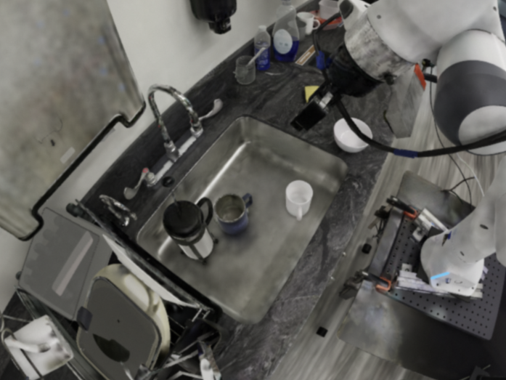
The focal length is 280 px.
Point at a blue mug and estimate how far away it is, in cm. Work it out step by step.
Position in the image: (233, 205)
Endpoints: (233, 193), (233, 234)
Apparent span = 234 − 193 = 41 px
Real span ≈ 12.4 cm
Distance from the camera = focal length × real span / apparent span = 280 × 12.4 / 41 = 84.7 cm
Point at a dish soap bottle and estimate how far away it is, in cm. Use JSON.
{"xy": [283, 27], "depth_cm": 90.4}
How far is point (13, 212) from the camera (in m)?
0.27
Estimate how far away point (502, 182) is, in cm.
40.4
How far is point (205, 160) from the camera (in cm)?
83.4
